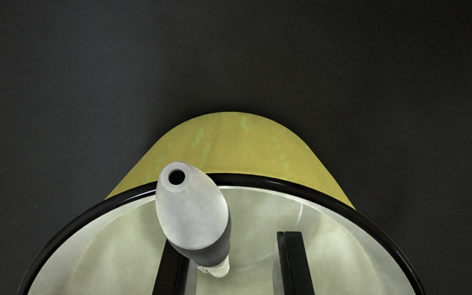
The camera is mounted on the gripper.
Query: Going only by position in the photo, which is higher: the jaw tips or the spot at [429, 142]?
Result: The spot at [429, 142].
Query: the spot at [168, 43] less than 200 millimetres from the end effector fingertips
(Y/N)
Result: Y.
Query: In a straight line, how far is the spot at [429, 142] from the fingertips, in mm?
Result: 106 millimetres.
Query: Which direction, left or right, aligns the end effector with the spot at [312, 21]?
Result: Right.
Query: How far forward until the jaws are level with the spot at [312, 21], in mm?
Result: 73 millimetres.
